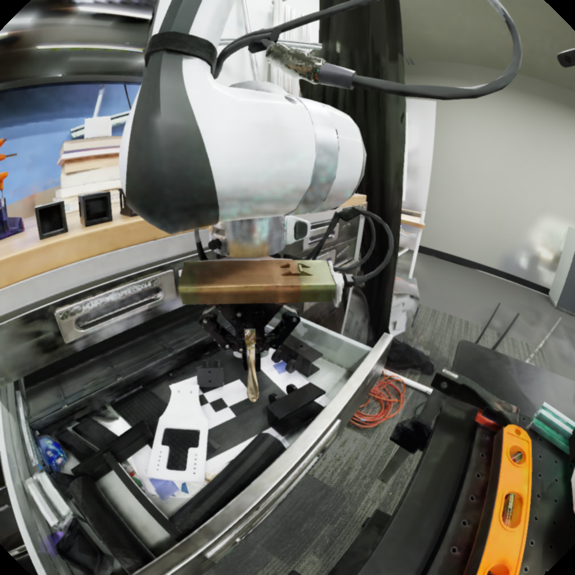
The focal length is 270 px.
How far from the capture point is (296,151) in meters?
0.14

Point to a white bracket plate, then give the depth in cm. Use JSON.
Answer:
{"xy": [185, 407], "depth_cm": 31.5}

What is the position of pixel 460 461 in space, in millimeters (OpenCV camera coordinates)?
(162, 164, 175)

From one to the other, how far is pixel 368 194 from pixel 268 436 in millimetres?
1123

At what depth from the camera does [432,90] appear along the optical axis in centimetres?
7.2

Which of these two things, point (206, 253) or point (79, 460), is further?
point (206, 253)

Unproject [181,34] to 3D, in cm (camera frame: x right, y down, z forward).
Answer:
(-5.4, -12.9, 8.4)

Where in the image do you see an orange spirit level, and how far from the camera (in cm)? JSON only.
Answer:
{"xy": [513, 470], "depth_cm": 12.0}

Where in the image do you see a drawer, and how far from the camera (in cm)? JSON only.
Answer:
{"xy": [32, 338], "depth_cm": 23.2}

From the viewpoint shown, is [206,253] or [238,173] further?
[206,253]

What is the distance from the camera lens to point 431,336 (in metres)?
1.74

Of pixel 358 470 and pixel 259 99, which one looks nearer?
pixel 259 99

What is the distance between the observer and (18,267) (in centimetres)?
20.5

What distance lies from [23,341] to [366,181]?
4.170 ft

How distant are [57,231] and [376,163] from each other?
1.18 metres

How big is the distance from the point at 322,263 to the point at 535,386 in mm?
365

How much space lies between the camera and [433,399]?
0.812ft

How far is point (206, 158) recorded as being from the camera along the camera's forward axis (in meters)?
0.12

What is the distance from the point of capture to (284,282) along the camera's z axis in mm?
220

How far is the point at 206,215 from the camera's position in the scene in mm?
144
